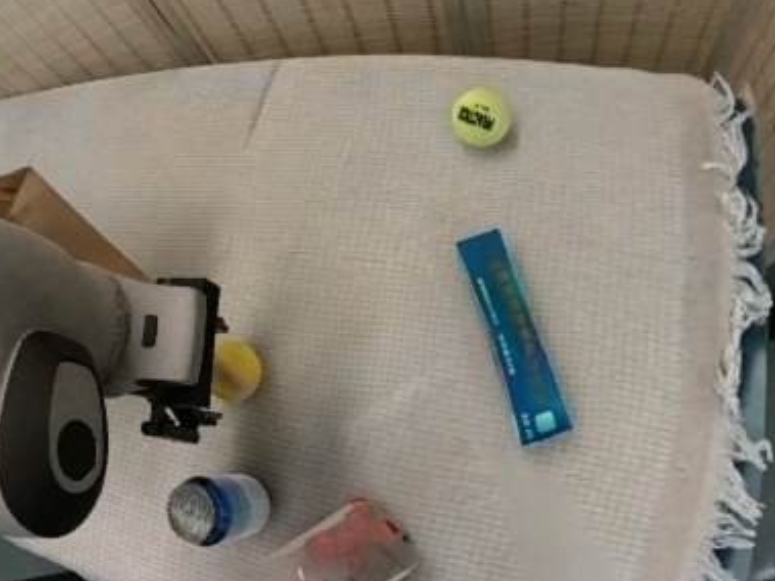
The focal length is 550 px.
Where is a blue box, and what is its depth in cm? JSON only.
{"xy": [516, 342], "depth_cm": 50.6}
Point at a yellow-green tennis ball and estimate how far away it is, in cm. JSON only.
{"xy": [483, 119], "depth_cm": 55.9}
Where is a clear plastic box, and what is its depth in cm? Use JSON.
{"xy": [383, 553], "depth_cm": 43.9}
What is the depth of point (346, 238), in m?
0.600
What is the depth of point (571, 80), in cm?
63.2
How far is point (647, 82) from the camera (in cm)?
62.6
